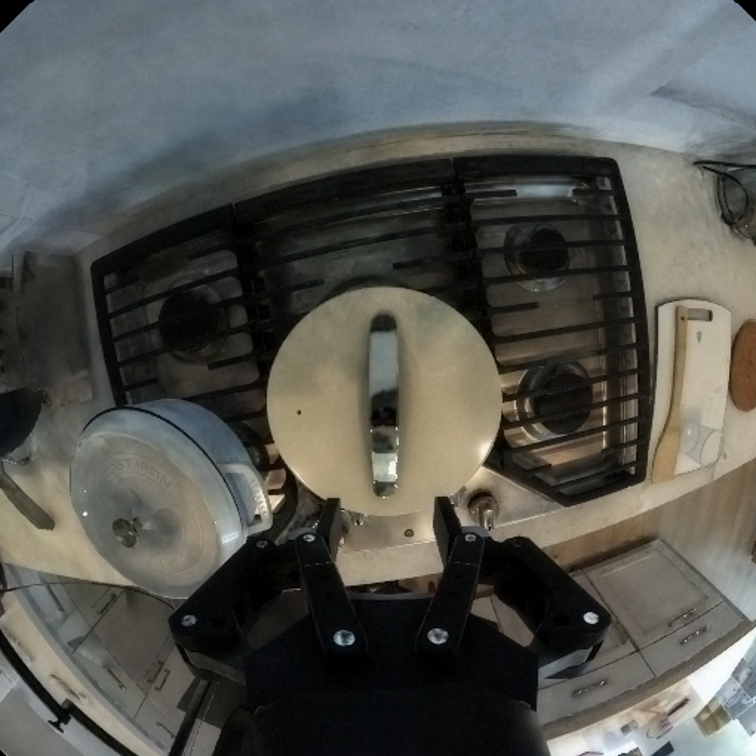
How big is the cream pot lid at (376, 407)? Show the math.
Real span ≈ 20.0 cm
Edges: (302, 482), (466, 318)
Span in pixels = √((466 − 302)² + (482 − 318)²) = 232 px
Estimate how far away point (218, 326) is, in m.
0.455
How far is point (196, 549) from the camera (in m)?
0.330
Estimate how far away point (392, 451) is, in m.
0.279
